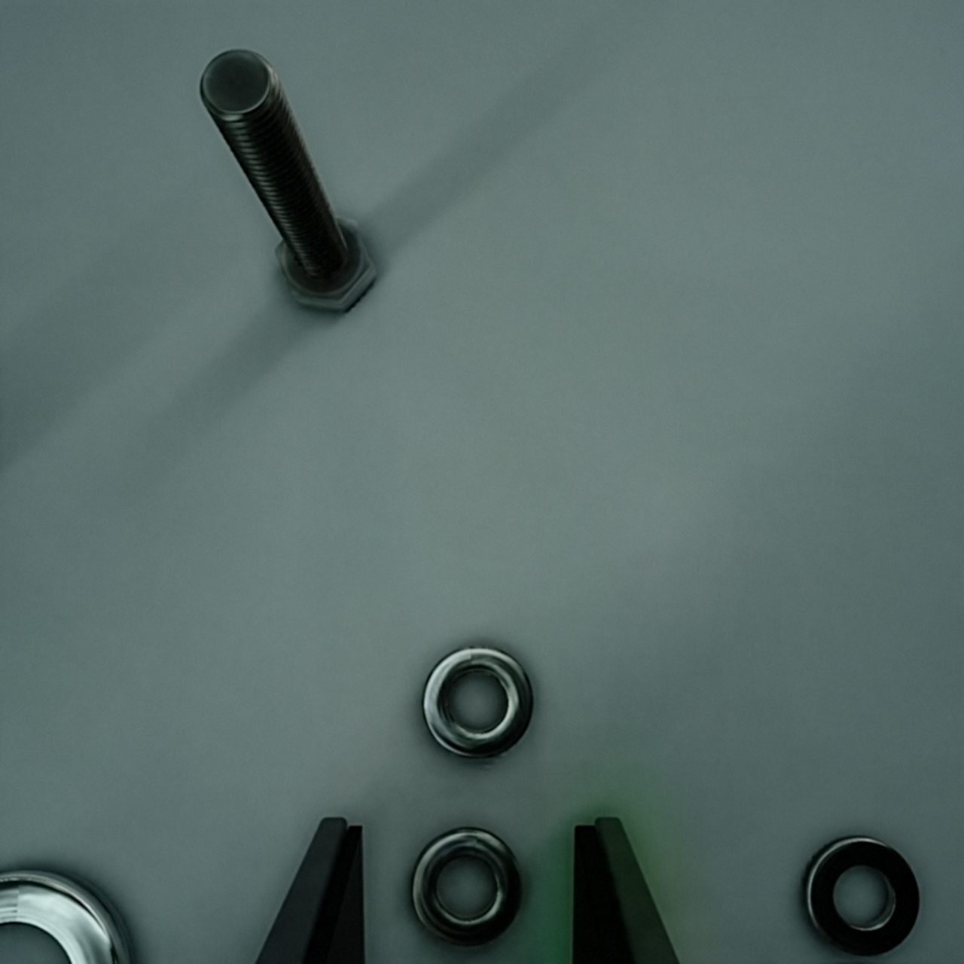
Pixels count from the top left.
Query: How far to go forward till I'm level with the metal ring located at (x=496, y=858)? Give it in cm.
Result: 1.5 centimetres
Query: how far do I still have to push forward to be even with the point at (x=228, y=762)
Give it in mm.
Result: 21 millimetres
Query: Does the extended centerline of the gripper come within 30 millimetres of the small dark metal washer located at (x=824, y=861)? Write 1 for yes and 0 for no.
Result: 0
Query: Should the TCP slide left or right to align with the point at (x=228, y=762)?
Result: left
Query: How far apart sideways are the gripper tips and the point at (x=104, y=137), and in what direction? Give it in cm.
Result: 7.2 centimetres to the left
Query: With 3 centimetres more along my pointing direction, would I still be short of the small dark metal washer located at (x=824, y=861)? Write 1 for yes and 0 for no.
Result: 0
